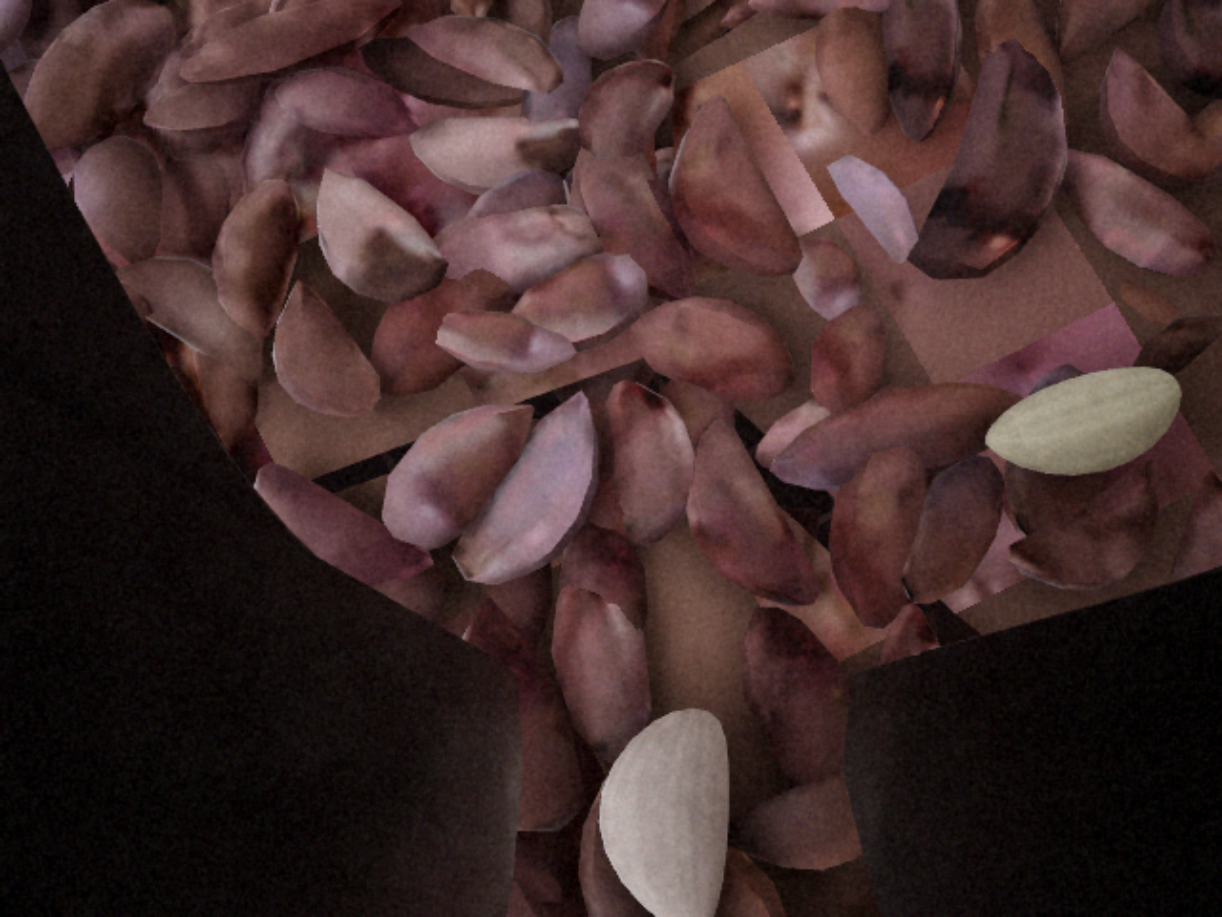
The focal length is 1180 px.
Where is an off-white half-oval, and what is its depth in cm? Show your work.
Pixel: (669, 782)
Endpoints: (599, 812), (728, 812)
Size in pixels = 728 - 599 = 129 px
True size ≈ 1.4 cm
Depth = focal length × true size / size in pixels = 1180 × 1.4 / 129 = 12.8 cm
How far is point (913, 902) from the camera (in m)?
0.089
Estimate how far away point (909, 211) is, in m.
0.148
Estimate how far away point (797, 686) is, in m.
0.134
